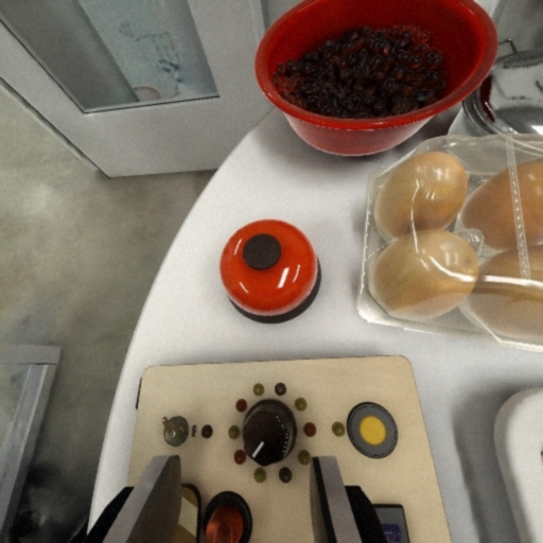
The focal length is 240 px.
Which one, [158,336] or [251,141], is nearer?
[158,336]

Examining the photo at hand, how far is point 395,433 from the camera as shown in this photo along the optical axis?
11.3 cm

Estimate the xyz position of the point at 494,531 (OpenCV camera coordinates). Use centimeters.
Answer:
(10.9, 12.7, 11.8)

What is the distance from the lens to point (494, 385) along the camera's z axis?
13.9 centimetres

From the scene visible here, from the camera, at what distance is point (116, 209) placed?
1.208 m

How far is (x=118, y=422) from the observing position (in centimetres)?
16.2

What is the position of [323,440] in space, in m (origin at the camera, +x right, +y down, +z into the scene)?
(0.026, 0.082, 0.118)

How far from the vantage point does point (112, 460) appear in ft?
0.505

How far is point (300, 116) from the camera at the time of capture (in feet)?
0.511

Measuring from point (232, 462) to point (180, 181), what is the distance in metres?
1.293

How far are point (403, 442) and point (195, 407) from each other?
4.12 inches

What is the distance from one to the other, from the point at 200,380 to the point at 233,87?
0.988 metres

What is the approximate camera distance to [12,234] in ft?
4.106

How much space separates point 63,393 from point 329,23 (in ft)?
4.252

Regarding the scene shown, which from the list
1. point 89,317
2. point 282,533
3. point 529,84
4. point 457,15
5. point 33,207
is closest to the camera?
point 282,533

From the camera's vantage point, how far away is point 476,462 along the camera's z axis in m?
0.128

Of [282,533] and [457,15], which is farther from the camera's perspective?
[457,15]
